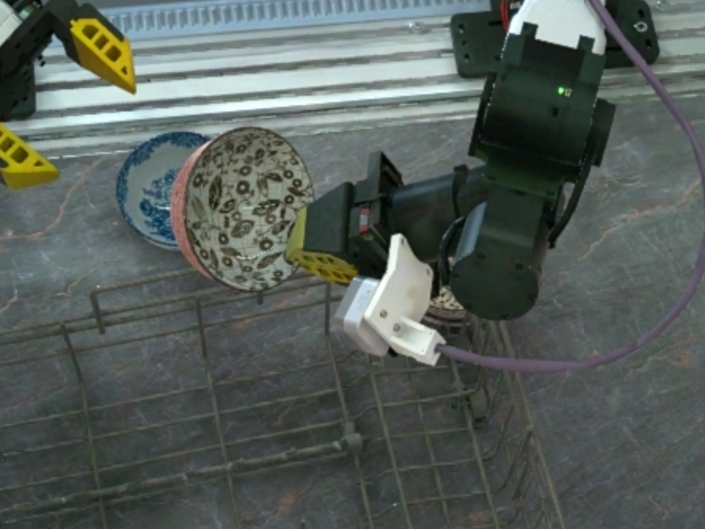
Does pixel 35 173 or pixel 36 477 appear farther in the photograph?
pixel 36 477

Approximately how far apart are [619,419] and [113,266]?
473 mm

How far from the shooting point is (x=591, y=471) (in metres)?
1.379

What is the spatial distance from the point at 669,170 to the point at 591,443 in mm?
287

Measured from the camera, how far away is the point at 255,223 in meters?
1.167

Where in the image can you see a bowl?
(225,203)

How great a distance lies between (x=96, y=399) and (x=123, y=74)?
0.355m

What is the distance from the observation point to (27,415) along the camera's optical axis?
54.32 inches

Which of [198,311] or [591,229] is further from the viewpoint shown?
[591,229]

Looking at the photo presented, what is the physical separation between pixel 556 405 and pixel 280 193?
377 millimetres

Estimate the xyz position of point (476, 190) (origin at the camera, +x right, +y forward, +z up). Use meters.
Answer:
(0.083, 1.063, 0.049)

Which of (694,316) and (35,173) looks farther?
(694,316)

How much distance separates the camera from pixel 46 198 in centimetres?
146.8

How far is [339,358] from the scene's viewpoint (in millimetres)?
1378

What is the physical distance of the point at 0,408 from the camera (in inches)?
54.38

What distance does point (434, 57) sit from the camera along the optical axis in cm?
156.2

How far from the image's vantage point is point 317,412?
139.2 cm

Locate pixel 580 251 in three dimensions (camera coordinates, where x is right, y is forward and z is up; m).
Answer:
(0.210, 1.467, 0.012)
